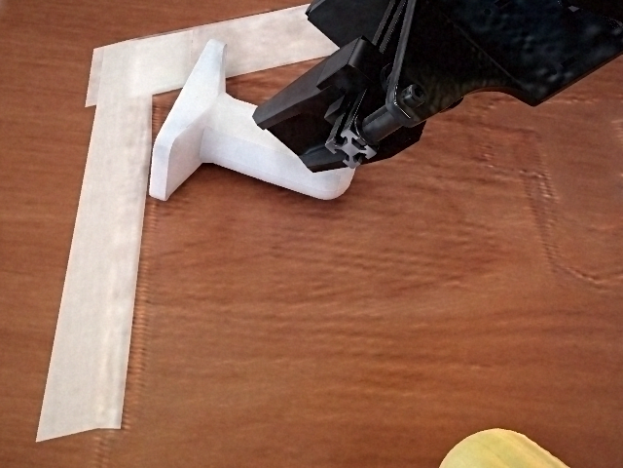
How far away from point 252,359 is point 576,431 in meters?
0.090

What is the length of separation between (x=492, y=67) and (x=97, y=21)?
0.169 metres

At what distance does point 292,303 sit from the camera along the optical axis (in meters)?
0.603

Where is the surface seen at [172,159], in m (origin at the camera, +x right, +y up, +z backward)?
(-0.039, 0.021, -0.612)

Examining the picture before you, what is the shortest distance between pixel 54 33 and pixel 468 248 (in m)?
0.150

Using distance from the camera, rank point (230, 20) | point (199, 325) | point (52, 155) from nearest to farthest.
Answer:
1. point (199, 325)
2. point (52, 155)
3. point (230, 20)

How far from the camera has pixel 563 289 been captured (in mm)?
612

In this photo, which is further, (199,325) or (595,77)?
(595,77)

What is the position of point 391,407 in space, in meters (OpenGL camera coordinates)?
(0.022, -0.047, -0.582)

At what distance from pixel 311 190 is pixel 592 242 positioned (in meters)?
0.083

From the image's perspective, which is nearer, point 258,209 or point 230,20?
point 258,209

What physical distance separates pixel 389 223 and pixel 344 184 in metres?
0.018

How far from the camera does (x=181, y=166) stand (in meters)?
0.620

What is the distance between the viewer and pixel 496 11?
0.540 meters

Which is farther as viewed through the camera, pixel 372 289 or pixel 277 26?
pixel 277 26

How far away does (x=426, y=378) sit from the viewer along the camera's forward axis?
589 millimetres

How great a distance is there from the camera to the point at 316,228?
62.2cm

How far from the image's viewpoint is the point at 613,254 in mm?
621

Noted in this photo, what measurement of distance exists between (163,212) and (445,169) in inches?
3.37

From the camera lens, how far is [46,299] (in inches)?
23.62

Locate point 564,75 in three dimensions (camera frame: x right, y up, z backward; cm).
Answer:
(6.4, 4.0, -54.8)

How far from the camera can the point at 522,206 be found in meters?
0.632

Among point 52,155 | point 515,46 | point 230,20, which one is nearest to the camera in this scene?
point 515,46
